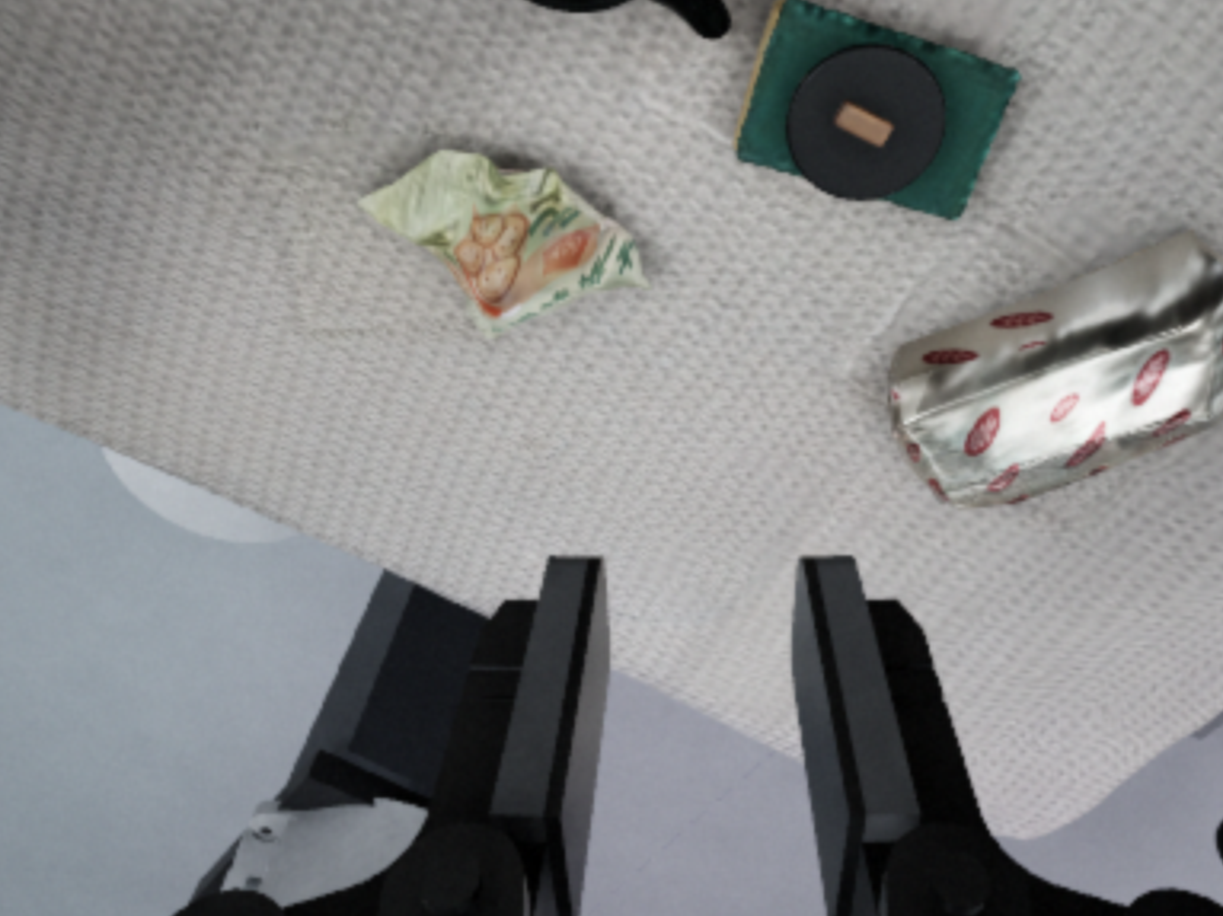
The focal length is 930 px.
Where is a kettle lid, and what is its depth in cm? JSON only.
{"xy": [882, 119], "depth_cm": 33.7}
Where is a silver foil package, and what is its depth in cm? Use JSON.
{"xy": [1170, 330], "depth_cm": 38.4}
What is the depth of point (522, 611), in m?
0.112
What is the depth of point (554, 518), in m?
0.495
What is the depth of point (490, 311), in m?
0.391
